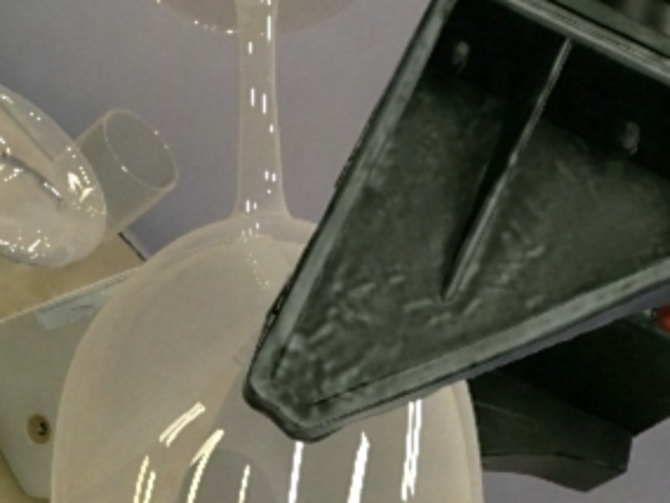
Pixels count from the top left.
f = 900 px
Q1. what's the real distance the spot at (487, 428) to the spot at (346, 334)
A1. 4.2 inches

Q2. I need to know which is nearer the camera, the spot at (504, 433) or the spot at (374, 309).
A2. The spot at (374, 309)

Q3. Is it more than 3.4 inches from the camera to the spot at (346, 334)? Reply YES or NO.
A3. YES

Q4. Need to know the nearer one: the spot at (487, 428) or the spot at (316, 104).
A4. The spot at (487, 428)

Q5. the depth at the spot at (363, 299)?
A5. 5.5 inches

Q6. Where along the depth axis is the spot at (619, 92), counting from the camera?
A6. 6.2 inches

